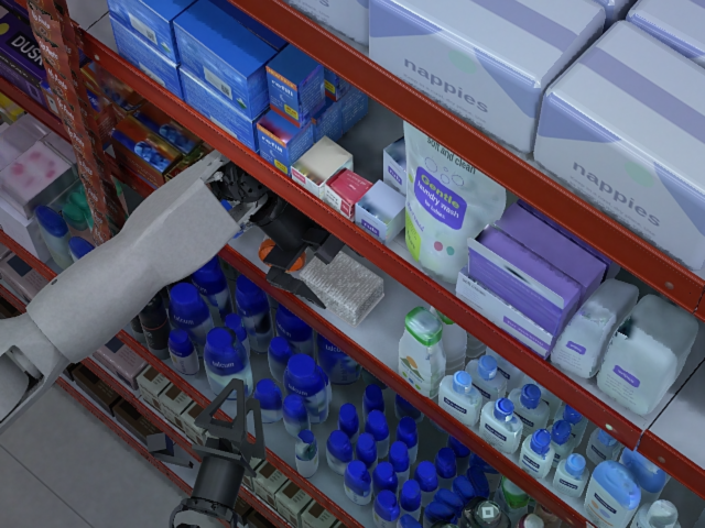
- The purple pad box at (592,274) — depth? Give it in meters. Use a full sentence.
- Looking through the camera, the purple pad box at (592,274) is about 1.44 m away.
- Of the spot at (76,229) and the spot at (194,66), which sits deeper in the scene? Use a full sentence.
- In terms of distance to the camera, between the spot at (76,229) and the spot at (194,66) the larger belongs to the spot at (76,229).
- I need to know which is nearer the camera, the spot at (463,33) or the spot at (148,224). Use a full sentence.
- Between the spot at (463,33) and the spot at (148,224), the one more in the foreground is the spot at (463,33).
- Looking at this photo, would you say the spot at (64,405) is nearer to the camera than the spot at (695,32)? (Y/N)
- N
